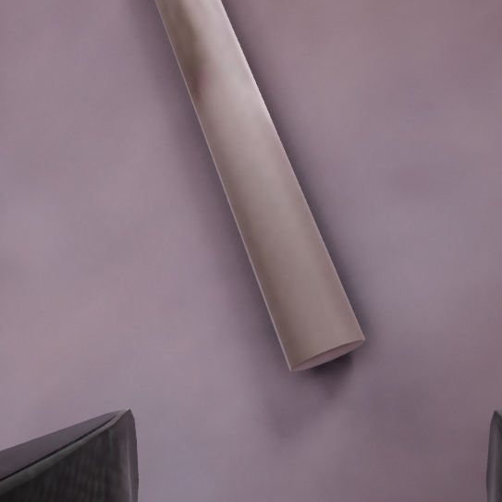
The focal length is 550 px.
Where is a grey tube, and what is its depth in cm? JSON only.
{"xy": [243, 128], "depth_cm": 19.4}
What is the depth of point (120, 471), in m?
0.06
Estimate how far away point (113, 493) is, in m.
0.06
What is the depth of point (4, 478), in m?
0.04
